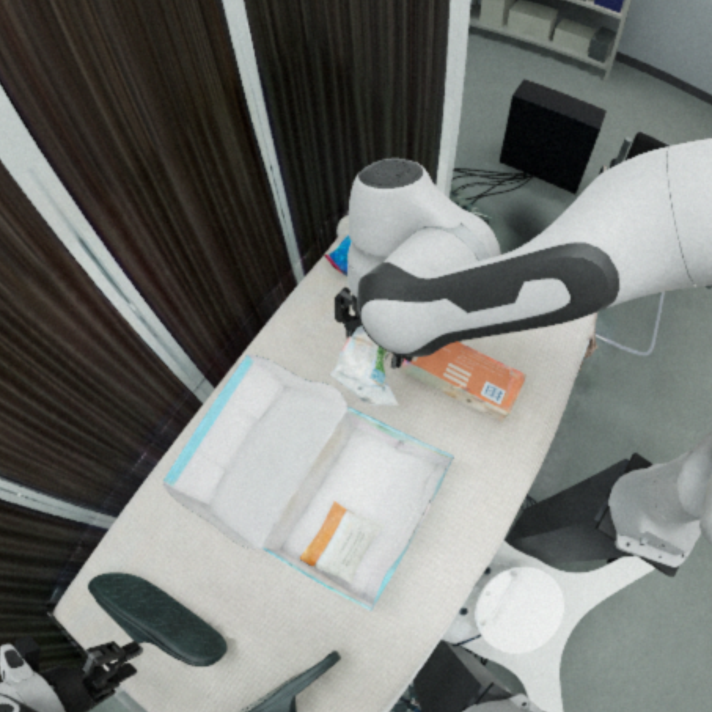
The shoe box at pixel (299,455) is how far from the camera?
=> 0.753 m
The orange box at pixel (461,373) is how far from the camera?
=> 0.830 m
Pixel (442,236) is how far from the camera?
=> 0.440 m
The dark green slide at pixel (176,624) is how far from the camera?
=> 0.652 m
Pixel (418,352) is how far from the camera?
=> 0.437 m
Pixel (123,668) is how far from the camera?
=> 0.528 m
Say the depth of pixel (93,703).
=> 0.456 m
